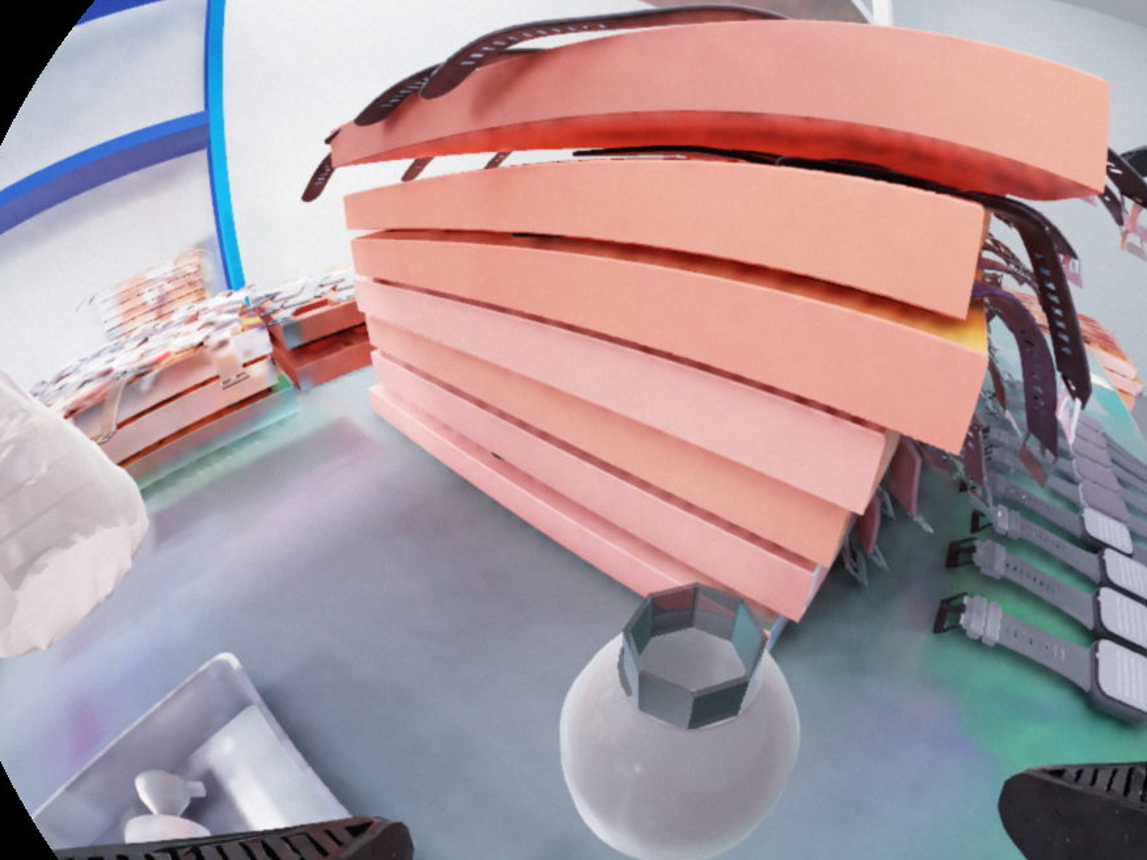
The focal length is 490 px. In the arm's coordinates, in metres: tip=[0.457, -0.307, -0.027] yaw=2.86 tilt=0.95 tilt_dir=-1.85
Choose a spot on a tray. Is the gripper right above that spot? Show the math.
Tray: at (720, 207)
Spot straight below the gripper: (697, 831)
Error right in the image ~ 0.008 m
Error up in the image ~ 0.096 m
Image right, in the arm's axes = (cos(yaw), sin(yaw)) = (cos(2.86), sin(2.86)) = (-0.961, 0.278)
Image up, in the arm's axes = (-sin(yaw), cos(yaw)) = (-0.278, -0.961)
Move = error right * image right + error up * image up = 0.008 * (-0.961, 0.278) + 0.096 * (-0.278, -0.961) = (-0.034, -0.090) m
Target = tip + move = (0.457, -0.307) + (-0.034, -0.090) = (0.423, -0.397) m
Distance to move = sqrt((-0.034)**2 + (-0.090)**2) = 0.096 m
Lined up (within 0.02 m)? 0.096 >= 0.02, so no
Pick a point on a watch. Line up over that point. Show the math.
Watch: at (1130, 687)
Spot straight below the gripper: (697, 831)
Error right in the image ~ 0.202 m
Error up in the image ~ 0.014 m
Image right, in the arm's axes = (cos(yaw), sin(yaw)) = (cos(2.86), sin(2.86)) = (-0.961, 0.278)
Image up, in the arm's axes = (-sin(yaw), cos(yaw)) = (-0.278, -0.961)
Move = error right * image right + error up * image up = 0.202 * (-0.961, 0.278) + 0.014 * (-0.278, -0.961) = (-0.198, 0.043) m
Target = tip + move = (0.457, -0.307) + (-0.198, 0.043) = (0.259, -0.264) m
Distance to move = sqrt((-0.198)**2 + 0.043**2) = 0.203 m
Lined up already (within 0.02 m)? 0.203 >= 0.02, so no
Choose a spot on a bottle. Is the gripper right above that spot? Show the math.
Bottle: at (692, 711)
Spot straight below the gripper: (697, 831)
Error right in the image ~ -0.003 m
Error up in the image ~ 0.017 m
Image right, in the arm's axes = (cos(yaw), sin(yaw)) = (cos(2.86), sin(2.86)) = (-0.961, 0.278)
Image up, in the arm's axes = (-sin(yaw), cos(yaw)) = (-0.278, -0.961)
Move = error right * image right + error up * image up = -0.003 * (-0.961, 0.278) + 0.017 * (-0.278, -0.961) = (-0.002, -0.017) m
Target = tip + move = (0.457, -0.307) + (-0.002, -0.017) = (0.455, -0.324) m
Distance to move = sqrt((-0.002)**2 + (-0.017)**2) = 0.017 m
Lined up (within 0.02 m)? 0.017 < 0.02, so yes
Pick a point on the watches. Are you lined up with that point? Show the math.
Watches: at (1071, 366)
Spot straight below the gripper: (697, 831)
Error right in the image ~ 0.119 m
Error up in the image ~ 0.075 m
Image right, in the arm's axes = (cos(yaw), sin(yaw)) = (cos(2.86), sin(2.86)) = (-0.961, 0.278)
Image up, in the arm's axes = (-sin(yaw), cos(yaw)) = (-0.278, -0.961)
Move = error right * image right + error up * image up = 0.119 * (-0.961, 0.278) + 0.075 * (-0.278, -0.961) = (-0.135, -0.039) m
Target = tip + move = (0.457, -0.307) + (-0.135, -0.039) = (0.322, -0.346) m
Distance to move = sqrt((-0.135)**2 + (-0.039)**2) = 0.141 m
Lined up (within 0.02 m)? 0.141 >= 0.02, so no
